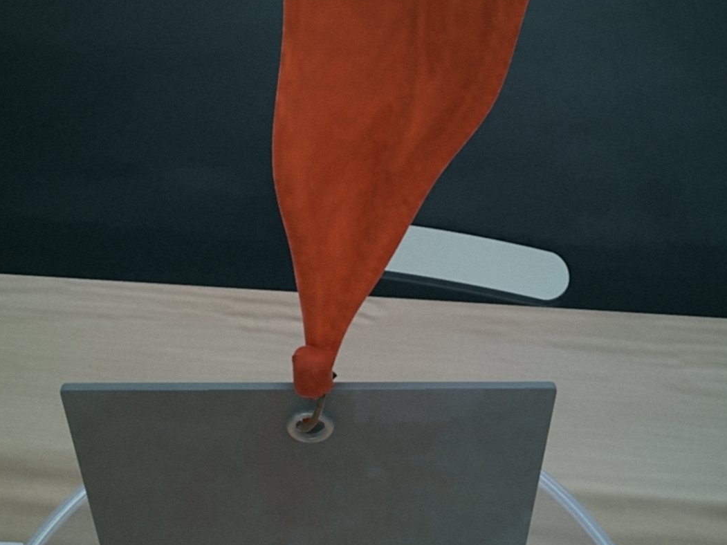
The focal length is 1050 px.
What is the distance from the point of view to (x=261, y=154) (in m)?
0.43

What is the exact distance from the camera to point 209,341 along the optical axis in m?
0.31

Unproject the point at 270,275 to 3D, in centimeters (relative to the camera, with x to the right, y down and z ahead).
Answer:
(-4.0, 0.1, 44.9)

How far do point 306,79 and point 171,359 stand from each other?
0.761ft

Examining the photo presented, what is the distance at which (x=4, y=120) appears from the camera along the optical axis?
41.6cm

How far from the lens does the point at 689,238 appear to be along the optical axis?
0.41m

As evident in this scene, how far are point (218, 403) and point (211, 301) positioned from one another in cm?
22.9

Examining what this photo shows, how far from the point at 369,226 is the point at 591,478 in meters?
0.20

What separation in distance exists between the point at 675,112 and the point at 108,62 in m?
0.22

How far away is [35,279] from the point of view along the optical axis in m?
0.33

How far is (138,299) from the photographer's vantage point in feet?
1.04

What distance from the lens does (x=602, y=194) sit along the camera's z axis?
41.6 centimetres

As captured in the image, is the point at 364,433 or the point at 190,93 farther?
the point at 190,93

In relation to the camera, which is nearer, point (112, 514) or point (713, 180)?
point (112, 514)

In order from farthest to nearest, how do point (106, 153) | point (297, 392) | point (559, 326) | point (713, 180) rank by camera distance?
1. point (106, 153)
2. point (713, 180)
3. point (559, 326)
4. point (297, 392)

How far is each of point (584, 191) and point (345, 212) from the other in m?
0.35

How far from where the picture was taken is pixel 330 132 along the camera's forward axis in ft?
0.26

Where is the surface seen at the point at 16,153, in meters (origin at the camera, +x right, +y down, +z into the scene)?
(-0.139, -0.048, 0.421)

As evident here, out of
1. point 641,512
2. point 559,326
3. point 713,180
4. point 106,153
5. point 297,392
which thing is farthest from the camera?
point 106,153

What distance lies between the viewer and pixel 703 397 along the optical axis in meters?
0.29

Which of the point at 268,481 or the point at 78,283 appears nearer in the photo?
the point at 268,481

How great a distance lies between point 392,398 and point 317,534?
0.02m

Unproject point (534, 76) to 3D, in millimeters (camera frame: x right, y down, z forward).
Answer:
(67, -77, 412)
